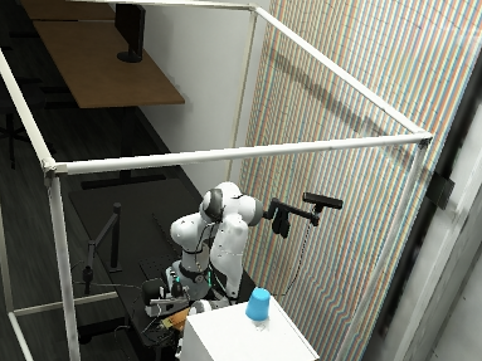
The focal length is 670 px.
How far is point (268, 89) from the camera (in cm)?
370.4
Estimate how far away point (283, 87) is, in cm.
355.0
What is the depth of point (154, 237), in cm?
318.1
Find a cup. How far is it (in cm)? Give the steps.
Pixel: (256, 310)
Edges: (256, 320), (259, 288)
Size in pixels = √((259 - 256)² + (320 - 288)²) = 32 px
Real size ≈ 10.3 cm
Distance from the camera = focal length × real size / size in pixels = 670 × 10.3 / 32 = 215.7 cm
